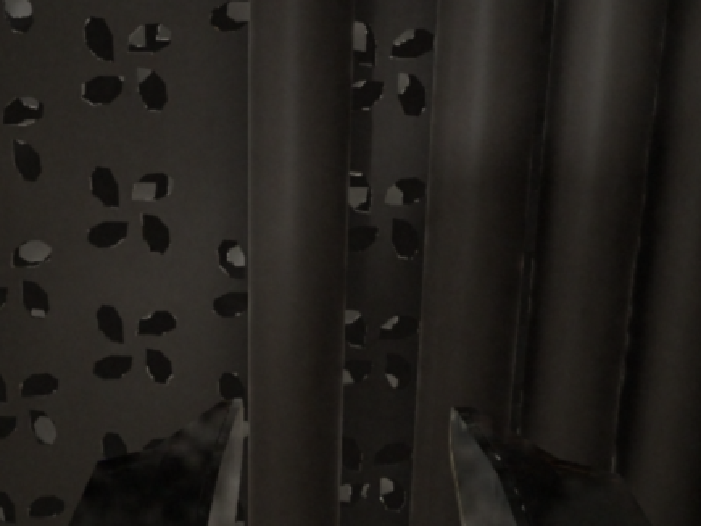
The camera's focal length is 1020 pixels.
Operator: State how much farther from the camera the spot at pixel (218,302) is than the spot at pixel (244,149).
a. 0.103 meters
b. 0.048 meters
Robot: b. 0.048 meters
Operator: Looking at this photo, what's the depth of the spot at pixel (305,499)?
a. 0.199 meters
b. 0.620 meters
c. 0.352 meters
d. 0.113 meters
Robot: a. 0.199 meters
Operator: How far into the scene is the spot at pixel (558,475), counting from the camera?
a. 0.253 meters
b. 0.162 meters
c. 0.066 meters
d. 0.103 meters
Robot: d. 0.103 meters
